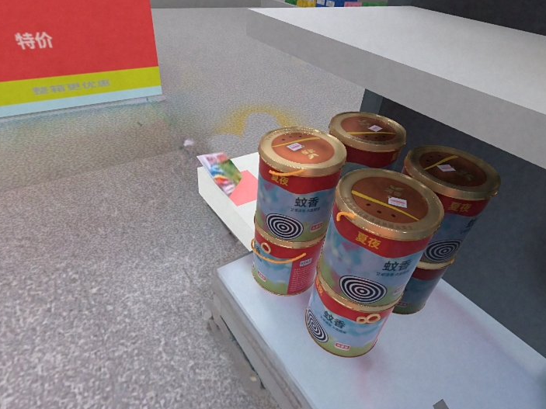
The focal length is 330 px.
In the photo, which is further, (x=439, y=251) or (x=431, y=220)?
(x=439, y=251)

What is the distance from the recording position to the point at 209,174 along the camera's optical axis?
1060 mm

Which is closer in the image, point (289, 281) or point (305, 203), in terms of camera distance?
point (305, 203)

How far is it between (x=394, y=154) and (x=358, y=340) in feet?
1.014

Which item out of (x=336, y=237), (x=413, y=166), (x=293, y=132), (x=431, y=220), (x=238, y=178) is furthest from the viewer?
(x=238, y=178)

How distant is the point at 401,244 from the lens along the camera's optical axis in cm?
37.9

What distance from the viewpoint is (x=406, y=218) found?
0.390 m

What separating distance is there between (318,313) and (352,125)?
32.7 cm

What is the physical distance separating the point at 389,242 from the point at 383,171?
12.9cm

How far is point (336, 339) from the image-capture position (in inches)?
20.52

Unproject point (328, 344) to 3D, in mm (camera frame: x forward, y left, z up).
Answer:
(539, -93, -232)

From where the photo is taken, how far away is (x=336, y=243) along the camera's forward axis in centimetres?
43.2

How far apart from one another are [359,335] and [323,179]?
247 mm

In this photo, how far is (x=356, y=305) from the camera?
17.99 inches

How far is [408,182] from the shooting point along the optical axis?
450 millimetres

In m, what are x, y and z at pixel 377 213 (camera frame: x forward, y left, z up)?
(0.394, -0.126, -0.010)

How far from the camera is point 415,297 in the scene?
0.588 m
